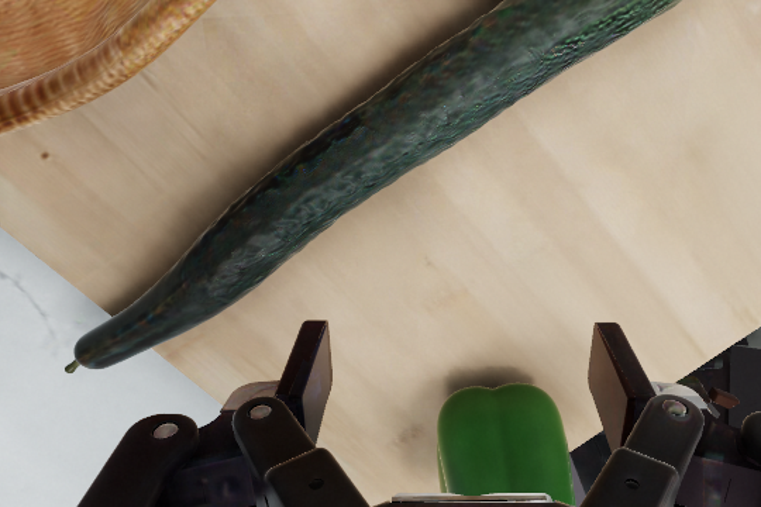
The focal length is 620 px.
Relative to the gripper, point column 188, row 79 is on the left.
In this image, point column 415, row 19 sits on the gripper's left.
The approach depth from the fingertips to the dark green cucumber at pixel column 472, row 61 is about 82 mm.
